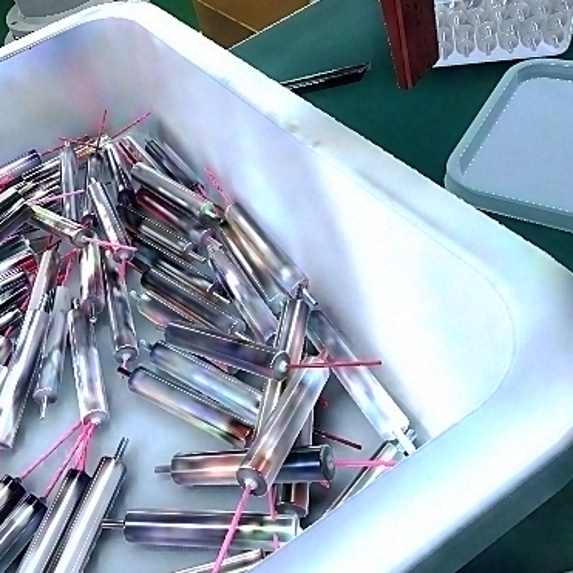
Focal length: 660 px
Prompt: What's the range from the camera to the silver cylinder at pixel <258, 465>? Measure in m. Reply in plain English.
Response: 0.218 m from the camera.

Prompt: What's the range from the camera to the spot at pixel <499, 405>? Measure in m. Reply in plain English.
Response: 0.172 m from the camera.

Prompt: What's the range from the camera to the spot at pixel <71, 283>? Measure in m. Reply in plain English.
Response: 0.340 m from the camera.

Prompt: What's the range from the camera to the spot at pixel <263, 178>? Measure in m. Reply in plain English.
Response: 0.297 m from the camera.

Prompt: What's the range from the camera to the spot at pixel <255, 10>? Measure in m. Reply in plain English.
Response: 1.338 m from the camera.

